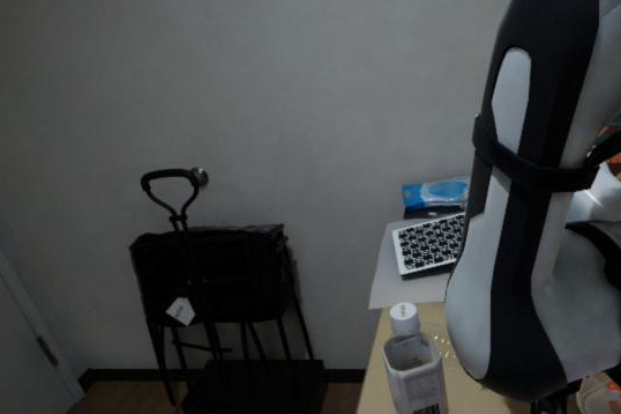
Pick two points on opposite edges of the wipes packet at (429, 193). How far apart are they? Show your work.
True size: about 15.7 cm
Endpoints: (402, 198), (462, 189)
Size in pixels = sqrt((462 - 402)^2 + (198 - 189)^2) = 61 px
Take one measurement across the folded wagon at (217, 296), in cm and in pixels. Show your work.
True size: about 51.4 cm
Endpoints: (145, 316), (294, 275)
Size in pixels = sqrt((294 - 145)^2 + (316 - 275)^2) = 155 px
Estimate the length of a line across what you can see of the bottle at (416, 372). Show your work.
True size: about 6.2 cm
Endpoints: (387, 378), (443, 367)
Size in pixels = sqrt((443 - 387)^2 + (378 - 367)^2) = 57 px
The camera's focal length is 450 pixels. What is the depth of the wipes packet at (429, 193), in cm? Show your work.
Distance = focal length * true size / size in pixels = 450 * 15.7 / 61 = 115.8 cm
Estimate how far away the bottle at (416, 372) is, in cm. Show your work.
Distance = focal length * true size / size in pixels = 450 * 6.2 / 57 = 48.9 cm
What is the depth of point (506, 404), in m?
0.609
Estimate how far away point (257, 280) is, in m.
1.318
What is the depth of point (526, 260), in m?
0.239
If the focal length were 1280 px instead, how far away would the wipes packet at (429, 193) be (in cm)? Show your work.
Distance = focal length * true size / size in pixels = 1280 * 15.7 / 61 = 329.4 cm
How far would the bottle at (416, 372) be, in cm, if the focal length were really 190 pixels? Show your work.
Distance = focal length * true size / size in pixels = 190 * 6.2 / 57 = 20.7 cm
